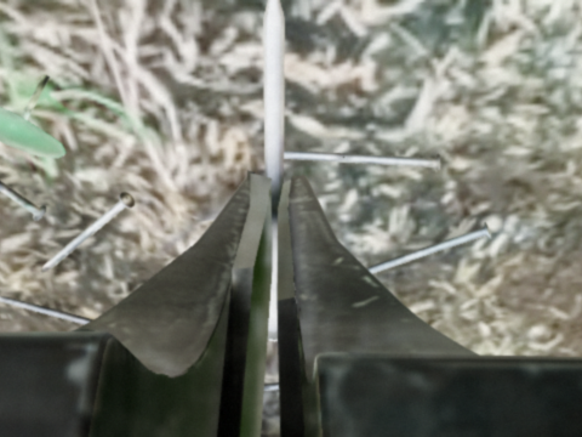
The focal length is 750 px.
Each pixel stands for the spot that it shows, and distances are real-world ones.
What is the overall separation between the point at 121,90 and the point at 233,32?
0.095 feet

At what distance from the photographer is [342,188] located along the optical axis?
19.2 cm

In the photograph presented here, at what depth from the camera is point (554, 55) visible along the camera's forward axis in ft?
0.55

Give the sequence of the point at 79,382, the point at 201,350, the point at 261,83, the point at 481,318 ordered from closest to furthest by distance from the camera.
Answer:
1. the point at 79,382
2. the point at 201,350
3. the point at 261,83
4. the point at 481,318

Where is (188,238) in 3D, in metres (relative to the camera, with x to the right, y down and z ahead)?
(-0.027, 0.005, 0.199)

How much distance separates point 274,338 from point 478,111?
71 millimetres

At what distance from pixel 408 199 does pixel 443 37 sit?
4.6 centimetres

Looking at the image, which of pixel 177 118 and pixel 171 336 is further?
pixel 177 118

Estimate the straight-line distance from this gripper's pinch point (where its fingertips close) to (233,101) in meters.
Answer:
0.04

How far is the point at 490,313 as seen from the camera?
220 mm

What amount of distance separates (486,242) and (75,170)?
0.359 ft

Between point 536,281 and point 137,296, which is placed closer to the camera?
point 137,296

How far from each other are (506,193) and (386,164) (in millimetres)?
34

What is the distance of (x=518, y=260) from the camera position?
0.21 meters

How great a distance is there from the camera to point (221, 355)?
87 millimetres

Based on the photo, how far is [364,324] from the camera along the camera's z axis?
0.263ft

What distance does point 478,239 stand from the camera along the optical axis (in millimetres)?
203

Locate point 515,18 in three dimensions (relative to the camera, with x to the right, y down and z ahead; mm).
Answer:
(48, -43, 162)

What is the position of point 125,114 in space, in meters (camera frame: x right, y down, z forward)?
(-0.039, -0.024, 0.175)

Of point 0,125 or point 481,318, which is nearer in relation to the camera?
point 0,125

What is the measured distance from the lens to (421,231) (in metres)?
0.20

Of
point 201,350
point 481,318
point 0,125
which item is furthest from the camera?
point 481,318

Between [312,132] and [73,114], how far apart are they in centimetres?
5.6

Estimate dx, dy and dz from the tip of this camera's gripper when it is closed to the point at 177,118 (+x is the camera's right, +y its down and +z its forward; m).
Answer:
(-0.023, -0.014, 0.031)

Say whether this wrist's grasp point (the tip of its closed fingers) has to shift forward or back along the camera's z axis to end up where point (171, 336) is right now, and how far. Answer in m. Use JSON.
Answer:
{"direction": "back", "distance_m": 0.066}

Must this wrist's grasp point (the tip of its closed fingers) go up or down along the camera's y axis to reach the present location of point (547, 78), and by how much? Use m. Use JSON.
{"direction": "up", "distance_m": 0.023}

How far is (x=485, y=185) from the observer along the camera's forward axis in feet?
0.62
